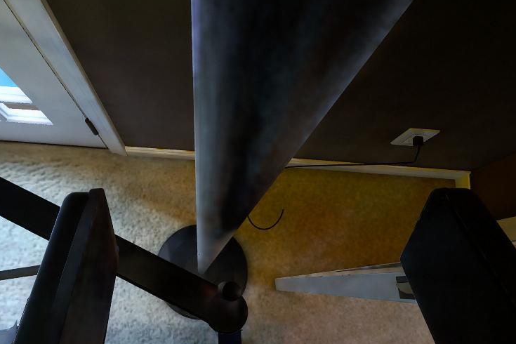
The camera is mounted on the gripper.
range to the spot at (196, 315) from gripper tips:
183 mm
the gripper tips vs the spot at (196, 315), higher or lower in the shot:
higher
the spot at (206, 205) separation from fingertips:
48 mm
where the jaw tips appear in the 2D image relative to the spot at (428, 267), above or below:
above
